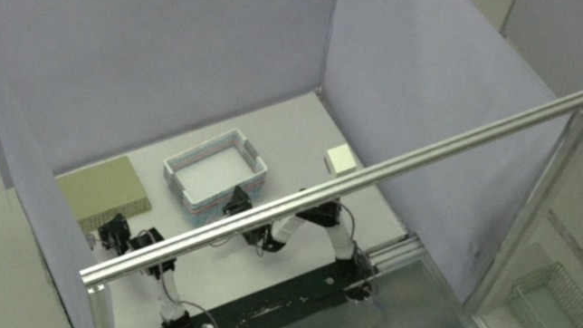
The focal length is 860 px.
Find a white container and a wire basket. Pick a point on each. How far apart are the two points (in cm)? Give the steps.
White container: at (231, 164), depth ~ 300.8 cm
Wire basket: at (542, 318), depth ~ 281.5 cm
Offset in the image plane ~ 115.2 cm
Depth offset = 300.8 - 281.5 = 19.3 cm
Distance = sqrt(offset in the image plane**2 + depth offset**2) = sqrt(115.2**2 + 19.3**2) = 116.8 cm
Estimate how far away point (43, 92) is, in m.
2.704
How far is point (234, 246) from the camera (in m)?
2.914
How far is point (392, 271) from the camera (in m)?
2.886
